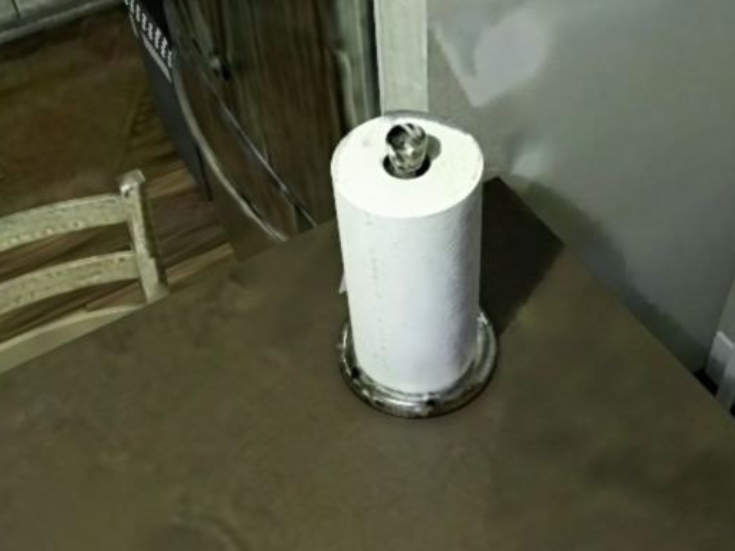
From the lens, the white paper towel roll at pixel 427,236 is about 90.6 centimeters away.
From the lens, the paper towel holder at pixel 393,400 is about 110.1 centimeters away.
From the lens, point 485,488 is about 105.2 centimeters away.
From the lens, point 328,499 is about 105.6 centimeters away.
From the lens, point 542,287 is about 121.2 centimeters away.
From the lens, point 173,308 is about 122.8 centimeters away.
